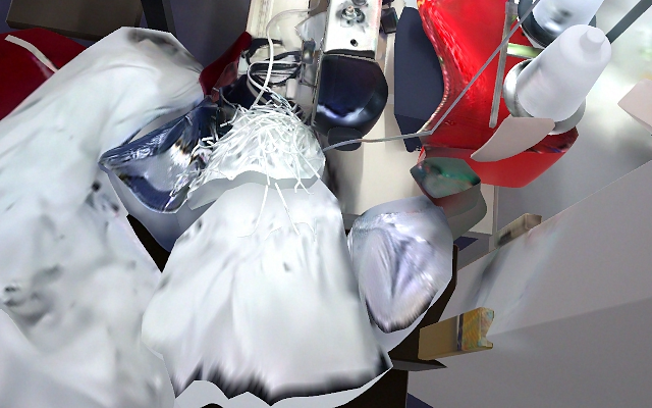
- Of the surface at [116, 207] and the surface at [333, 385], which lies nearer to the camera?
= surface at [333, 385]
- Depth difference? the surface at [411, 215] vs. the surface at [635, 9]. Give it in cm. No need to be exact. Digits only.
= 20
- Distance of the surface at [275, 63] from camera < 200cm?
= Yes.
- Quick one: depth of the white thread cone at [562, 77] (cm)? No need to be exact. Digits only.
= 91
